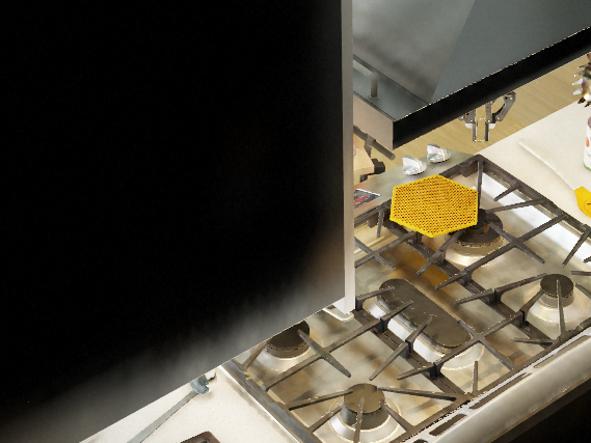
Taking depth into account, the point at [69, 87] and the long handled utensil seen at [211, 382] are 1.14 m apart.
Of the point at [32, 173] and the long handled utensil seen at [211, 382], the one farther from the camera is the long handled utensil seen at [211, 382].
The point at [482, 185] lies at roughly 3.06 m from the camera.
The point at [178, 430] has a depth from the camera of 2.53 m.
